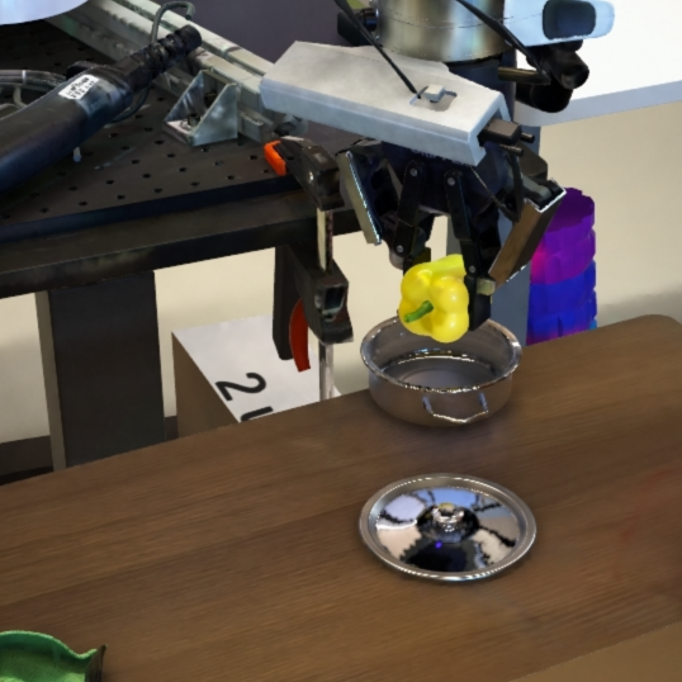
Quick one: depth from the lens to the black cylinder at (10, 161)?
About 1086mm from the camera.
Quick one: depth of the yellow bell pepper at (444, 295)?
About 1015mm from the camera.
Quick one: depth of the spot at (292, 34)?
About 1421mm from the camera.
